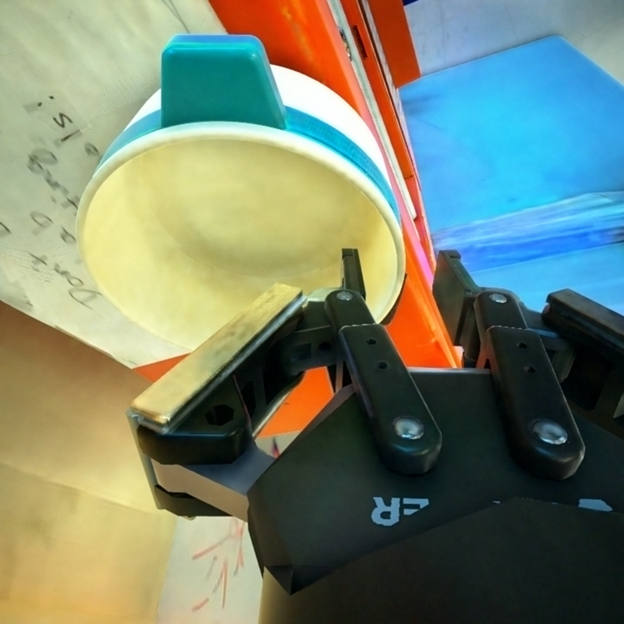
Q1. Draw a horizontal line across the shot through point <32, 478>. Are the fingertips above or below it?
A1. Above

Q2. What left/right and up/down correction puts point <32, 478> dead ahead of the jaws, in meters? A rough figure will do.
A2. Left 0.26 metres, down 0.21 metres

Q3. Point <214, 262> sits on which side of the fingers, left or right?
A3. Left

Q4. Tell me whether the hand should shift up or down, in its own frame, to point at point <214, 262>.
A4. Down

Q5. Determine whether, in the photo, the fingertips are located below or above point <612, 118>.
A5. Below

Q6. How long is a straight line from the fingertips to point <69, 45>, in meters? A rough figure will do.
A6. 0.15 metres

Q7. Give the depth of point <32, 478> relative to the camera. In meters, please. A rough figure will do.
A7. 0.32 metres

